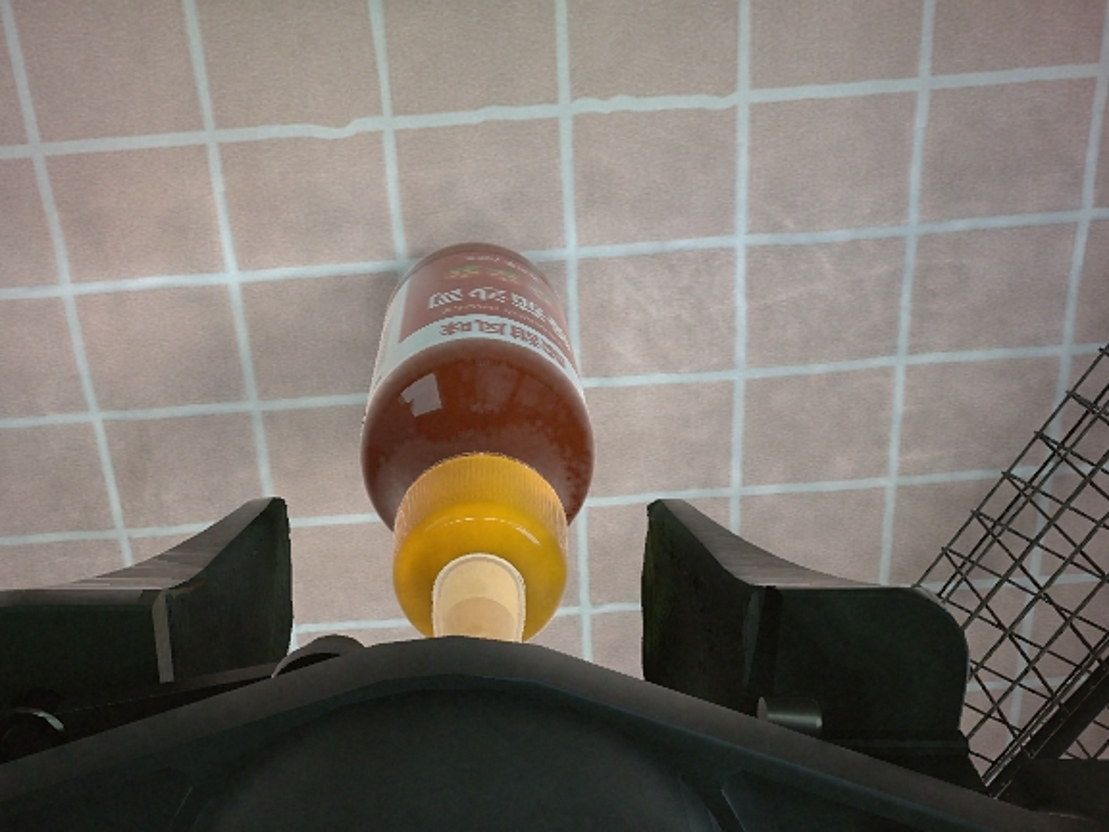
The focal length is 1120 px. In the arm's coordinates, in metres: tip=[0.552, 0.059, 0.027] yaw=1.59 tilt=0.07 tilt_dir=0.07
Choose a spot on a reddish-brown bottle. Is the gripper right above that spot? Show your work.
Reddish-brown bottle: pixel (507, 343)
Where the gripper would land: (466, 537)
Gap right in the image ~ 0.008 m
Gap up in the image ~ 0.024 m
Image right, in the arm's axes = (cos(yaw), sin(yaw)) = (cos(1.59), sin(1.59)) = (-0.019, 1.000)
Image up, in the arm's axes = (-sin(yaw), cos(yaw)) = (-1.000, -0.019)
Move = gap right * image right + gap up * image up = 0.008 * (-0.019, 1.000) + 0.024 * (-1.000, -0.019) = (-0.024, 0.008) m
Goal = tip + move = (0.552, 0.059) + (-0.024, 0.008) = (0.528, 0.067) m
Length of the move = sqrt((-0.024)**2 + 0.008**2) = 0.025 m
Lined up (within 0.02 m)? 0.025 >= 0.02, so no
